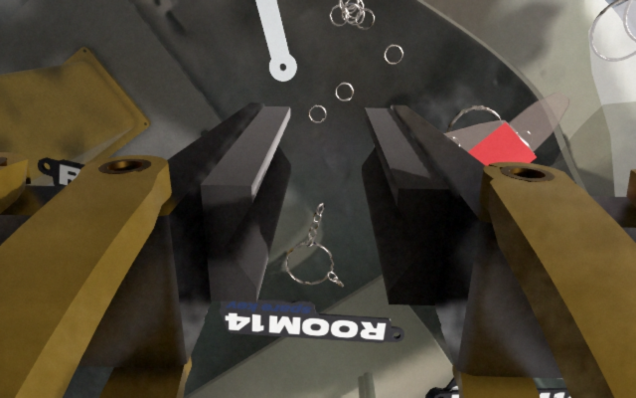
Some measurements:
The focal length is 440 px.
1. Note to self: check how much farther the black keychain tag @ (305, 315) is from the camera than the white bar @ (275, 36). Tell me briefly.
Just about 5.1cm.
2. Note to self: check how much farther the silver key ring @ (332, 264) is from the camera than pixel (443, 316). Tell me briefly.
Just about 15.7cm.
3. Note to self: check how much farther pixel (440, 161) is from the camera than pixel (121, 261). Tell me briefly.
Just about 3.7cm.
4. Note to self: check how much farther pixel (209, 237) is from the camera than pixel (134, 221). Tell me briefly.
Just about 2.7cm.
